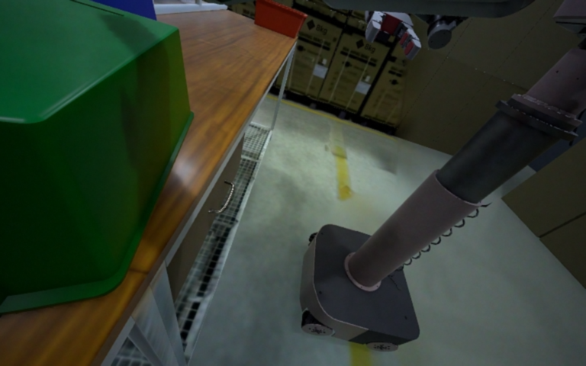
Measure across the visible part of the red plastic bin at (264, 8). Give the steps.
Actual size ≈ 30.6 cm
Edge pixels: (255, 9), (301, 26)
Apparent size = √((301 - 255)² + (26 - 9)²) = 49 px
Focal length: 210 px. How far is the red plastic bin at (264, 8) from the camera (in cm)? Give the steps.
Distance from the camera = focal length × actual size / apparent size = 210 × 30.6 / 49 = 131.1 cm
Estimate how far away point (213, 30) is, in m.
0.930
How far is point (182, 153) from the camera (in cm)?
31.9
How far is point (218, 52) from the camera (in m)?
0.731
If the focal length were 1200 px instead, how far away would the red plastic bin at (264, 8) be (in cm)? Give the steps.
Distance from the camera = focal length × actual size / apparent size = 1200 × 30.6 / 49 = 749.4 cm
